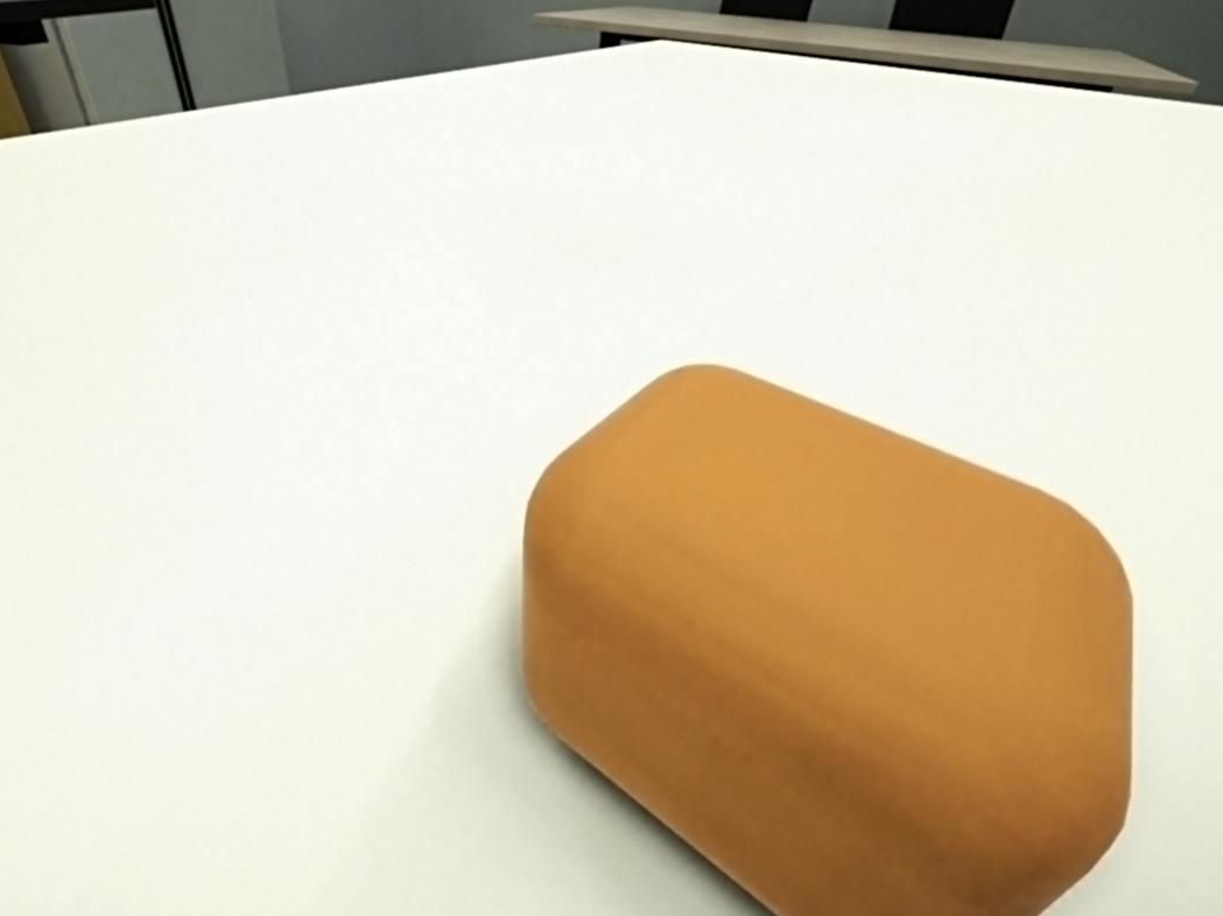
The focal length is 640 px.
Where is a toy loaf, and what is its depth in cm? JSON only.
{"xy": [911, 643], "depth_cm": 5.2}
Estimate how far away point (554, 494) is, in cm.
6.9
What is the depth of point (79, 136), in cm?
33.3
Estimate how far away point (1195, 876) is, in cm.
8.1
